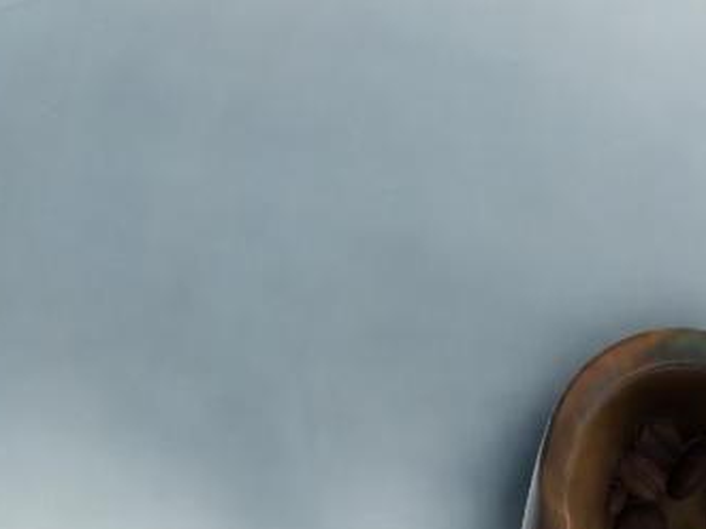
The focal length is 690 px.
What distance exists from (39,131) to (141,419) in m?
0.069

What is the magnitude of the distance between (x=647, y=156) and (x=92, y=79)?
11.4cm

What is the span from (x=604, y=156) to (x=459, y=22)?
3.7 cm

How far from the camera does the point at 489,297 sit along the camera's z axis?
111 mm

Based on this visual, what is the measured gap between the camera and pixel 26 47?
151 mm

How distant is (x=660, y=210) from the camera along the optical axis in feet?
0.347

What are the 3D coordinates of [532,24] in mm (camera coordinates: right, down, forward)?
(31, -44, 117)

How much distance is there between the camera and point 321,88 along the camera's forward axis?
12.6 cm

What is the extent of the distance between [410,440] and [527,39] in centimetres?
7.3

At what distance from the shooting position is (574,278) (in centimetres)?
10.8

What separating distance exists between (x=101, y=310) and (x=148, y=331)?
0.012 metres

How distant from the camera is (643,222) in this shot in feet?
0.349

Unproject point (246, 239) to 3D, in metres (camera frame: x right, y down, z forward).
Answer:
(-0.019, -0.005, 0.125)

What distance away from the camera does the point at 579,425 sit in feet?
0.279

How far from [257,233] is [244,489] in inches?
1.79

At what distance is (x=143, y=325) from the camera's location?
0.129 m

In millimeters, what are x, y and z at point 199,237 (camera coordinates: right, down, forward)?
(-29, -5, 128)

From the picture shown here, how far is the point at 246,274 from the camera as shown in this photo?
0.407ft
